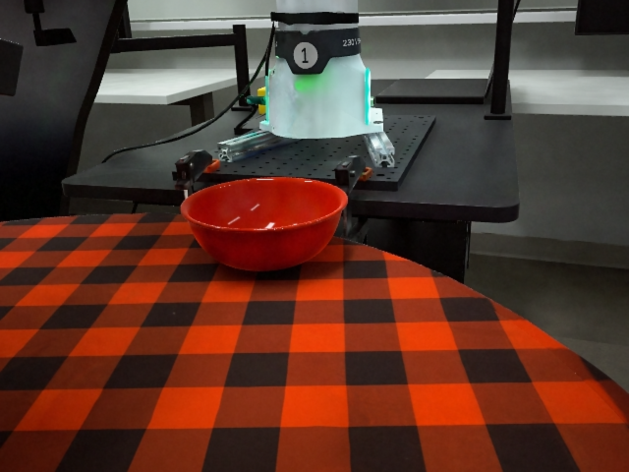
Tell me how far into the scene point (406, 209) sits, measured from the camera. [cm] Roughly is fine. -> approx. 68 cm
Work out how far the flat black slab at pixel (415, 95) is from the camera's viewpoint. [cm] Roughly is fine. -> approx. 133 cm
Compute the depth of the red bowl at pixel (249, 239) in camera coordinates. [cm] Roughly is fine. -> approx. 51 cm
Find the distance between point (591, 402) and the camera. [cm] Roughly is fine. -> approx. 36 cm
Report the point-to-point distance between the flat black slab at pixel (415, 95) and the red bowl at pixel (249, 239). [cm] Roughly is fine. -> approx. 92 cm
